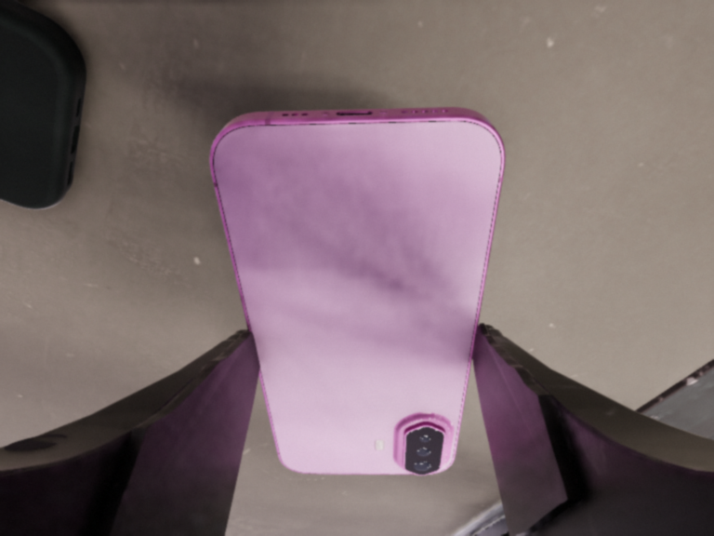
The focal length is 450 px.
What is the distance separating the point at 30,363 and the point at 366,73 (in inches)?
10.26

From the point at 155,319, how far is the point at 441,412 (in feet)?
0.53

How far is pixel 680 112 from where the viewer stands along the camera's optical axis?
0.532 ft

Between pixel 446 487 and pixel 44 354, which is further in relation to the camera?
pixel 446 487

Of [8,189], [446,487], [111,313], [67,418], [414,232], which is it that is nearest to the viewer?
[414,232]

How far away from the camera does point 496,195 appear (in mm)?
110

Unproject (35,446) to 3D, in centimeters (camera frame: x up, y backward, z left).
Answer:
(-2.7, -6.9, 4.9)

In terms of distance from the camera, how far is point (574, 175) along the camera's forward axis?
180 millimetres

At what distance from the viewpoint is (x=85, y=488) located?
6.4 cm

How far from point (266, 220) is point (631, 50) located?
5.30 inches

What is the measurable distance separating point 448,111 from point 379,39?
63mm

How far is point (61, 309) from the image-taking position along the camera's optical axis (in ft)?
0.77

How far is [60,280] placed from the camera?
0.22 metres

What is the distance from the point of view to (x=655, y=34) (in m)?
0.15

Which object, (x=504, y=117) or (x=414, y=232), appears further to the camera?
(x=504, y=117)

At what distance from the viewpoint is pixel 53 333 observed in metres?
0.25

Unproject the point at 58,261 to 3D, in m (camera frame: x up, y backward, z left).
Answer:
(0.003, -0.214, 0.144)
